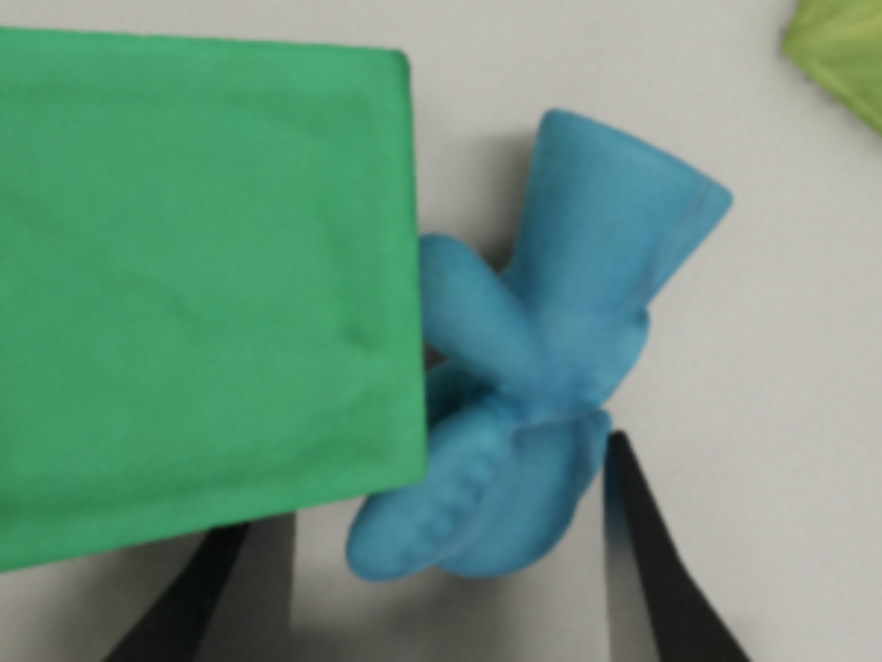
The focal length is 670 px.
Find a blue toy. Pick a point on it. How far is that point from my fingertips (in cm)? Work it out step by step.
Where the fingertips would meet: at (448, 453), depth: about 12.3 cm
Blue toy: at (505, 470), depth: about 11.3 cm
Ahead = object depth - fingertip depth = 11.3 - 12.3 = -1.0 cm
Right of the fingertips: about 1.0 cm
Down from the fingertips: about 0.2 cm
Straight-line distance = sqrt(ahead^2 + right^2 + down^2) = sqrt((-1.0)^2 + 1.0^2 + 0.2^2) = 1.4 cm
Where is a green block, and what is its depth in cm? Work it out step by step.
Position in the image: (200, 311)
Edge pixels: (91, 32), (197, 529)
Size in the image = sqrt((197 - 91)^2 + (529 - 32)^2) = 508 px
True size: about 5.3 cm
Depth = focal length * true size / size in the image = 670 * 5.3 / 508 = 7.0 cm
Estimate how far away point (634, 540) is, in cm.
10.1
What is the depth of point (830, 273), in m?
0.189
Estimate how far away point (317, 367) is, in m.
0.080
